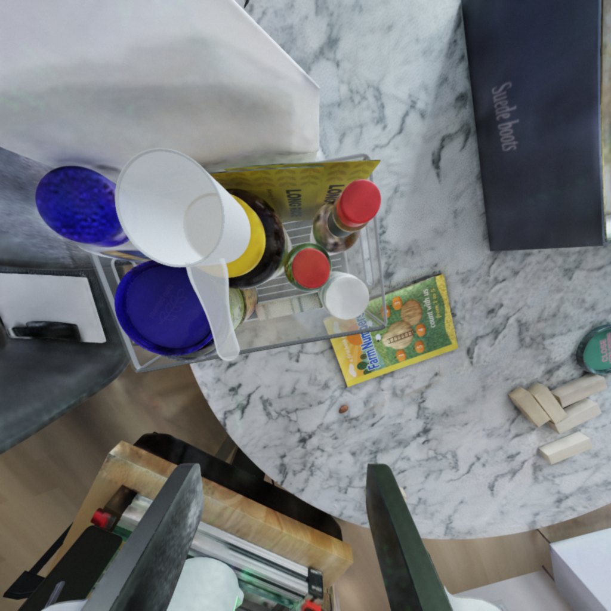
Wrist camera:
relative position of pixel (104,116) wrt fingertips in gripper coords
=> 8cm left, 14cm up and 4cm forward
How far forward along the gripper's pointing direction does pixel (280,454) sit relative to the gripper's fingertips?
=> 25cm
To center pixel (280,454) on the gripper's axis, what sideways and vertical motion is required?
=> 4cm left and 27cm down
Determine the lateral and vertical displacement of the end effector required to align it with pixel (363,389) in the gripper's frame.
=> 11cm right and 13cm down
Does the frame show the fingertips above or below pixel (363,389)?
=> below
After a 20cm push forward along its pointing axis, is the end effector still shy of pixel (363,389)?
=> yes
